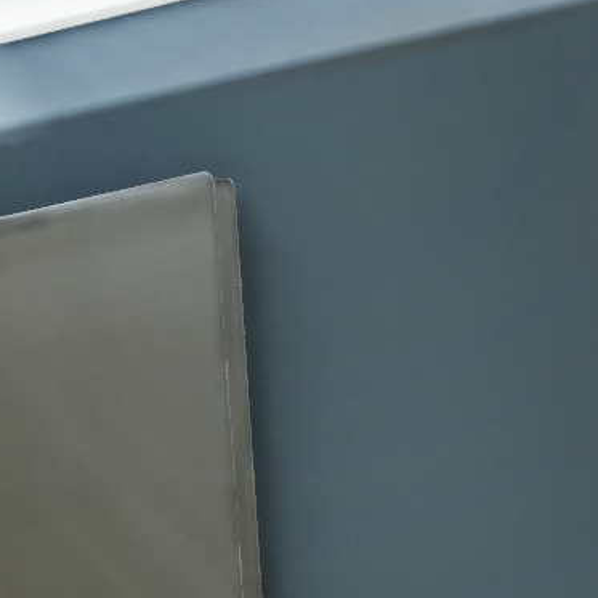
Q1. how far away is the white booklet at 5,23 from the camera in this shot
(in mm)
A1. 1115 millimetres

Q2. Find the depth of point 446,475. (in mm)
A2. 1188 millimetres

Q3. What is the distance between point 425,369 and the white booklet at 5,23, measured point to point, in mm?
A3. 161 millimetres

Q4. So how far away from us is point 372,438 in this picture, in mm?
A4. 1172 millimetres

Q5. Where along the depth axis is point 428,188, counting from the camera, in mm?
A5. 1134 millimetres

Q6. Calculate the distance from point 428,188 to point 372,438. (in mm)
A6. 82 millimetres

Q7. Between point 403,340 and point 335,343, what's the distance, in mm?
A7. 21 millimetres

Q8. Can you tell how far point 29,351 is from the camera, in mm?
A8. 1085 millimetres

